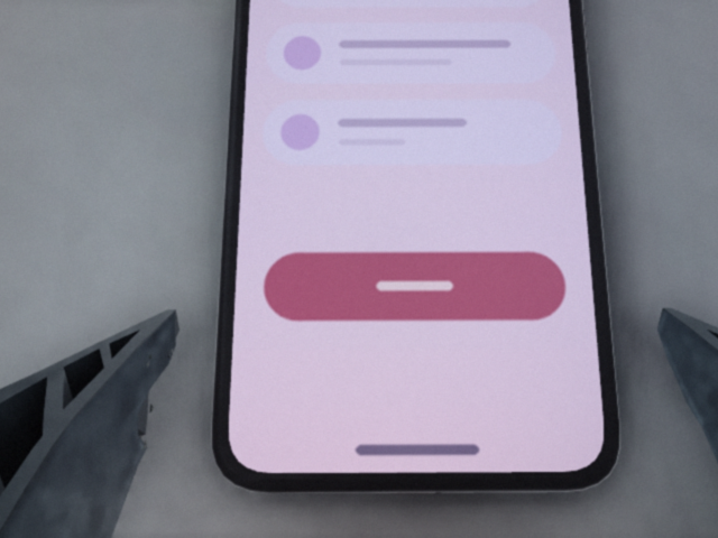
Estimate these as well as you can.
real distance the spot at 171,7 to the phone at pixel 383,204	2.8 inches
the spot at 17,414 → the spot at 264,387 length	1.8 inches
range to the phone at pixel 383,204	5.4 inches
